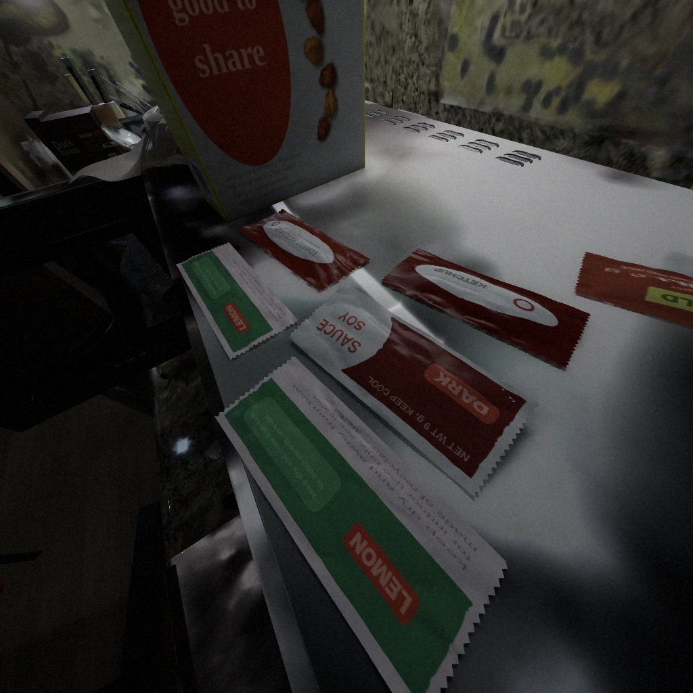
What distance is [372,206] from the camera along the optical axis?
17.4 cm

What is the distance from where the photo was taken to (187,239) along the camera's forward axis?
16.5 cm

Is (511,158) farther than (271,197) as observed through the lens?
Yes

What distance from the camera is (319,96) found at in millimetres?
160

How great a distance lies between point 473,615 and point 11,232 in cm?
44.5

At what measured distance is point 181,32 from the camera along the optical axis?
0.367 ft

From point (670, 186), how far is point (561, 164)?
0.219 feet

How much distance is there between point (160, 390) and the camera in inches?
17.17

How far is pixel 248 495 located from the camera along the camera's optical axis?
0.248 ft

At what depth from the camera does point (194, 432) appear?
386mm

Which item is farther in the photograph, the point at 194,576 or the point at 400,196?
the point at 400,196

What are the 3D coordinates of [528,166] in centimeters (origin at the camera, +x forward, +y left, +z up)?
(19.3, -14.5, 14.4)

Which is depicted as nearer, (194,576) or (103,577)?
(194,576)

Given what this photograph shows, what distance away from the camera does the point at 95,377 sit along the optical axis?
0.384 meters

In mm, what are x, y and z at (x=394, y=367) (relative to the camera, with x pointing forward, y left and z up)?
(90, -18, -8)

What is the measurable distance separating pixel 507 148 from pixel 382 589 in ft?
1.036
